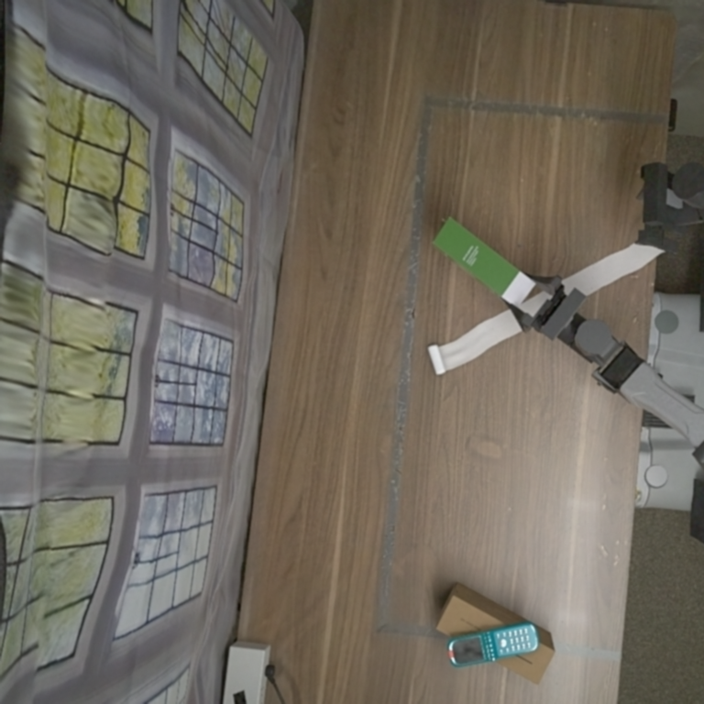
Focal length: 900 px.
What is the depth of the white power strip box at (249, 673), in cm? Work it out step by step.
Real span: about 8.5 cm
Endpoints: (227, 671), (273, 677)
Apparent span = sqrt((273 - 227)^2 + (677 - 671)^2) = 46 px
Distance = focal length * real span / apparent span = 900 * 8.5 / 46 = 166.3 cm
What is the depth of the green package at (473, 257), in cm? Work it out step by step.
Real span: about 18.9 cm
Endpoints: (440, 231), (525, 297)
Apparent span = sqrt((525 - 440)^2 + (297 - 231)^2) = 108 px
Distance = focal length * real span / apparent span = 900 * 18.9 / 108 = 157.5 cm
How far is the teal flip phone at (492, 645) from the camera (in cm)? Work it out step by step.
Real span: about 15.6 cm
Endpoints: (449, 655), (538, 635)
Apparent span = sqrt((538 - 449)^2 + (655 - 635)^2) = 91 px
Distance = focal length * real span / apparent span = 900 * 15.6 / 91 = 154.3 cm
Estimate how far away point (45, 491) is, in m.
1.015
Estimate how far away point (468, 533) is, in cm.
172.9
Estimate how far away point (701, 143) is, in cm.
263.6
